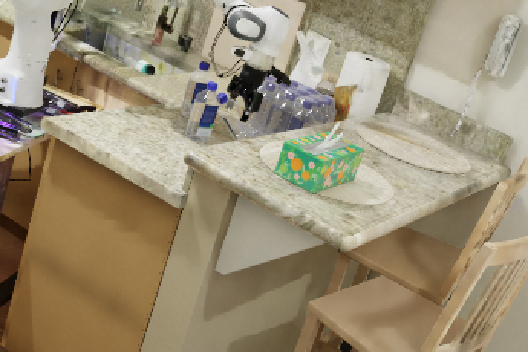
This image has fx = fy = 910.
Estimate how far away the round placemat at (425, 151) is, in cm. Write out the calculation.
Physical size ~ 39.6 cm
Edge pixels: (356, 126), (471, 169)
Size in the image = sqrt((471 - 356)**2 + (169 - 126)**2) = 123 px
Distance = focal length * physical size / size in the image = 910 * 39.6 / 123 = 293.0 cm
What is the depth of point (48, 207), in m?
2.56
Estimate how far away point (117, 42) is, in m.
3.61
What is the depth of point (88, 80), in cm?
318.6
